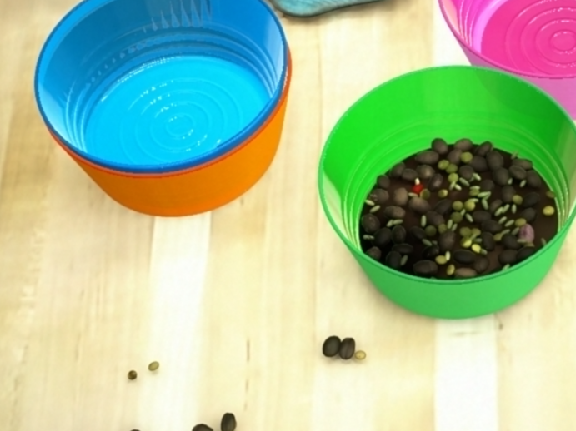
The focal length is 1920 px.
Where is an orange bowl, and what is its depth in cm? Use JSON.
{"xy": [190, 189], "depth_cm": 87.1}
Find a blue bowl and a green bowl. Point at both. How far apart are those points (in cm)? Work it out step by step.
Blue bowl: at (165, 51), depth ≈ 94.6 cm
Green bowl: at (553, 148), depth ≈ 86.8 cm
Offset across the image ≈ 19.0 cm
Depth offset = 94.6 − 86.8 = 7.8 cm
Total distance = √(offset across the image² + depth offset²) = √(19.0² + 7.8²) = 20.5 cm
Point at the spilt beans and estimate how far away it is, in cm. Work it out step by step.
Position in the image: (349, 344)
Opposite edges: (322, 345), (354, 349)
Apparent span = √((354 − 322)² + (349 − 345)²) = 32 px
True span ≈ 1.5 cm
Distance = focal length × true span / apparent span = 1920 × 1.5 / 32 = 90.0 cm
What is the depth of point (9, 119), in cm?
95.1
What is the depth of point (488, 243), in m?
0.858
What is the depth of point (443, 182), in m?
0.887
